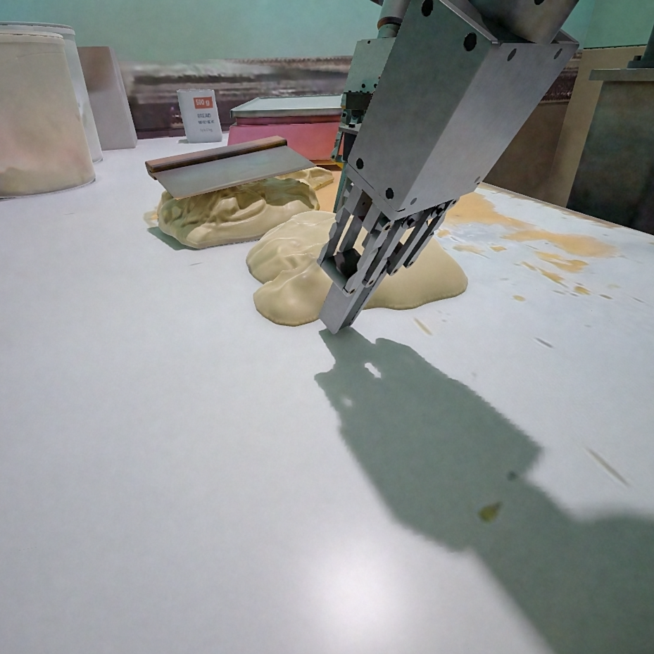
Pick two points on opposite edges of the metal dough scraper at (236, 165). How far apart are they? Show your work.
Physical span ≈ 19.7 cm
Endpoints: (158, 181), (297, 153)
Apparent span = √((297 - 158)² + (181 - 153)²) = 142 px
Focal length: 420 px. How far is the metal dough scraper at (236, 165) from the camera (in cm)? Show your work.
Distance = focal length × physical span / apparent span = 420 × 19.7 / 142 = 58.3 cm
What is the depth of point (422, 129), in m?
0.18
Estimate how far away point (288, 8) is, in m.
1.36
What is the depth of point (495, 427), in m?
0.25
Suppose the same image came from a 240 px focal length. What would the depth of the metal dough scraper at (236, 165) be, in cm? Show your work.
Distance = focal length × physical span / apparent span = 240 × 19.7 / 142 = 33.3 cm
